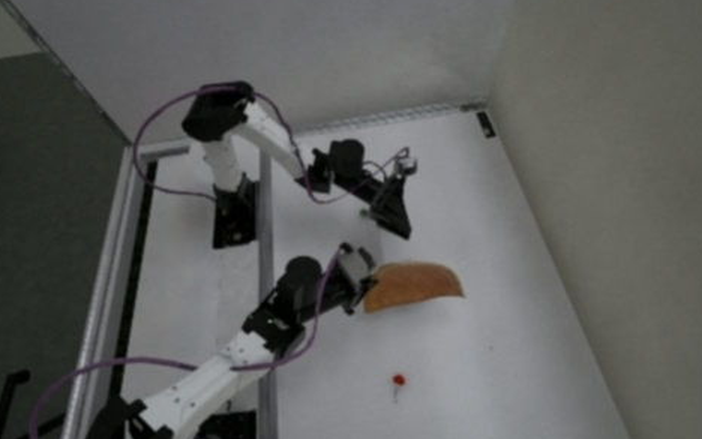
For this image, determine the depth of the triangular dish at 429,280.
[A] 252.0 centimeters
[B] 81.1 centimeters
[C] 172.7 centimeters
[D] 118.3 centimeters
[B] 81.1 centimeters
Is pixel 143,223 out past 80 centimeters from the camera?
[A] No
[B] Yes
[B] Yes
Quick one: depth of pixel 434,150?
[A] 242.5 centimeters
[B] 52.6 centimeters
[C] 520.6 centimeters
[D] 112.9 centimeters
[D] 112.9 centimeters
How far away does pixel 399,164 sit from the point where this was shot?
[A] 41.4 centimeters
[B] 80.8 centimeters
[C] 157.6 centimeters
[B] 80.8 centimeters
please estimate depth for pixel 476,381
[A] 132.6 centimeters
[B] 217.9 centimeters
[C] 80.7 centimeters
[D] 49.1 centimeters
[C] 80.7 centimeters
